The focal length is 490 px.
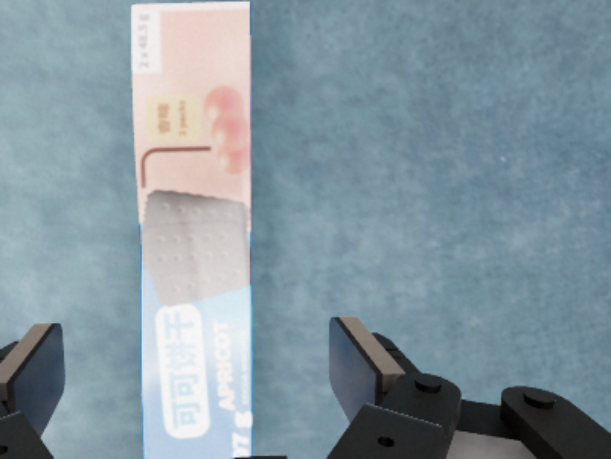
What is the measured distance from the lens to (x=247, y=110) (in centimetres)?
20.3

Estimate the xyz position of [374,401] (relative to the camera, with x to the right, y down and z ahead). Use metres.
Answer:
(0.013, 0.037, 0.116)

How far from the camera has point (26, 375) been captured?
105mm

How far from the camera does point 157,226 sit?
202 millimetres

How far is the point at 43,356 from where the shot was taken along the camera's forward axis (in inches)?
4.59

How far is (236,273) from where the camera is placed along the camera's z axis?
0.212 m

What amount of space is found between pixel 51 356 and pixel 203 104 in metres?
0.117

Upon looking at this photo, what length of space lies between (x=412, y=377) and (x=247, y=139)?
0.407 ft

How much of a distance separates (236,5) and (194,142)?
2.32 inches

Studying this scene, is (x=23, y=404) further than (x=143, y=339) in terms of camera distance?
No

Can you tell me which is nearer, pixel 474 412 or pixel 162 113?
pixel 474 412

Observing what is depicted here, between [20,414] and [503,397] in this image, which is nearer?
[20,414]

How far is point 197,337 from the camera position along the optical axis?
212 mm

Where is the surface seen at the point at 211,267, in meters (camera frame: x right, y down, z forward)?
(-0.042, 0.016, 0.209)

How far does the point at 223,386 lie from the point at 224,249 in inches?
2.42

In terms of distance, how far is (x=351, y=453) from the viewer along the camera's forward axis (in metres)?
0.077

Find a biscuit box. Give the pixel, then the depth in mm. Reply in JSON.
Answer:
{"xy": [177, 105], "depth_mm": 195}

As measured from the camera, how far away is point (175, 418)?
0.707ft
